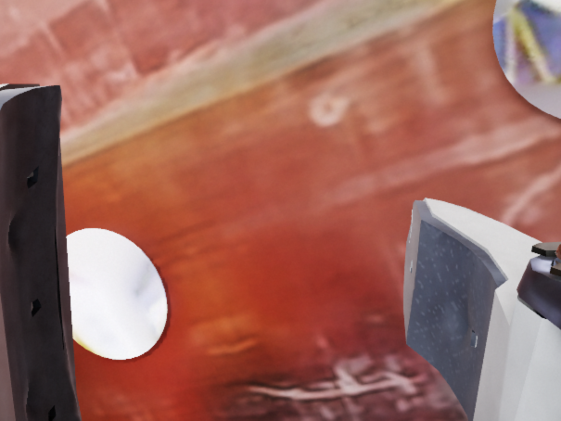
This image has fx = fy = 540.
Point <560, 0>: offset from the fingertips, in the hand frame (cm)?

7.7 to the right / 4.2 up / 4.3 forward

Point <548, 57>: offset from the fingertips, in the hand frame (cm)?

7.7 to the right / 2.9 up / 4.3 forward

